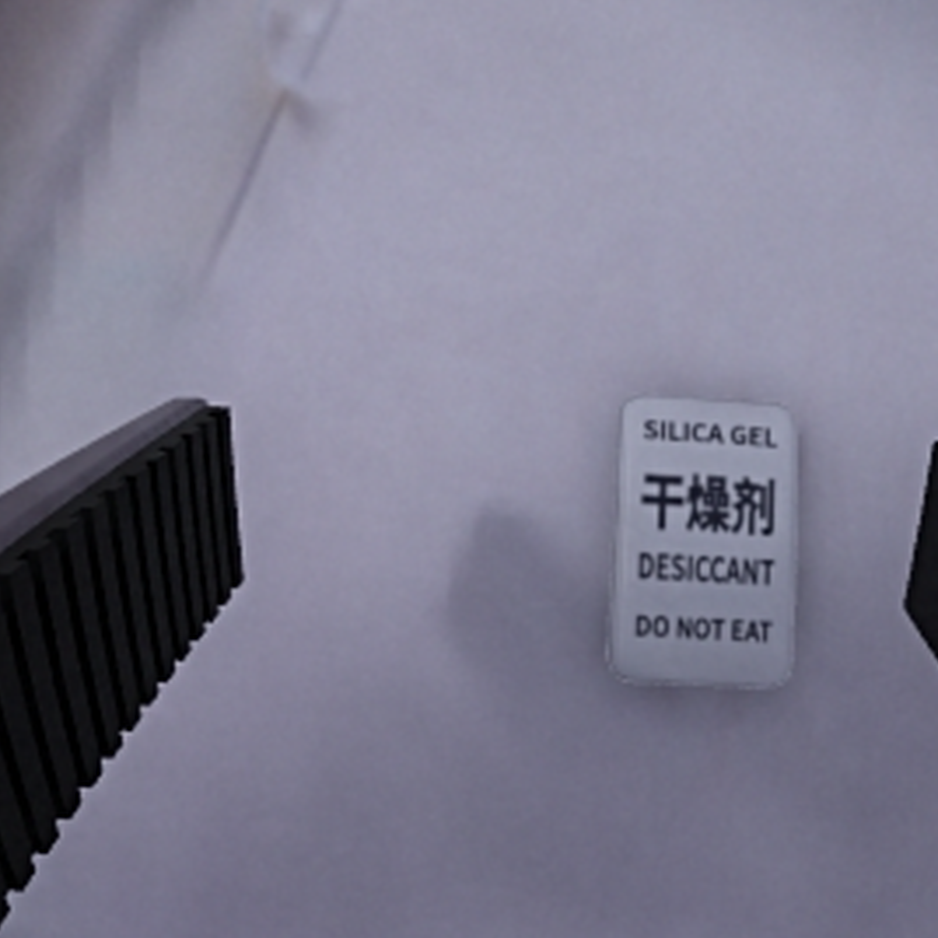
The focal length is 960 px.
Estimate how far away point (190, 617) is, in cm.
9.0
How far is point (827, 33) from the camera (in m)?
0.154
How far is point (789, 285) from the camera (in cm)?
15.1
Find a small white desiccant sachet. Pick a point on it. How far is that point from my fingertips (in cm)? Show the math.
Where the fingertips would meet: at (580, 469), depth: about 11.2 cm
Small white desiccant sachet: at (694, 614), depth: about 14.3 cm
Ahead = object depth - fingertip depth = 14.3 - 11.2 = 3.1 cm
Right of the fingertips: about 1.7 cm
Down from the fingertips: about 1.7 cm
Total distance = sqrt(ahead^2 + right^2 + down^2) = sqrt(3.1^2 + 1.7^2 + 1.7^2) = 3.9 cm
